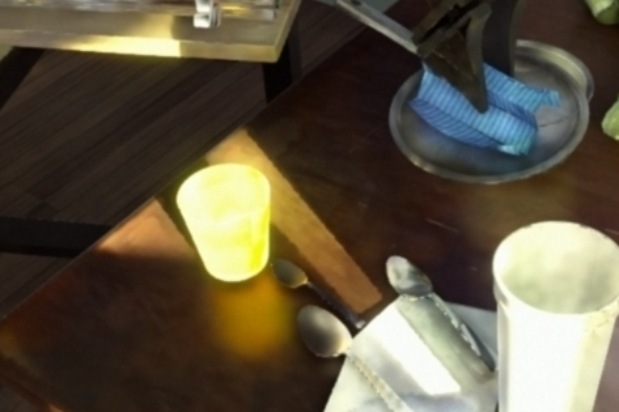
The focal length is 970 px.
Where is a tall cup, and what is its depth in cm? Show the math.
Pixel: (556, 339)
Endpoints: (498, 341), (609, 341)
Apparent span = 609 - 498 = 111 px
Physical span ≈ 7.6 cm
Distance = focal length × physical span / apparent span = 970 × 7.6 / 111 = 66.4 cm
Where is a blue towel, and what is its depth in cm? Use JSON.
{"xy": [505, 90], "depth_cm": 89.1}
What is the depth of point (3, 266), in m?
2.000
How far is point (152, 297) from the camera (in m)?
0.888
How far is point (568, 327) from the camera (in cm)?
62.1
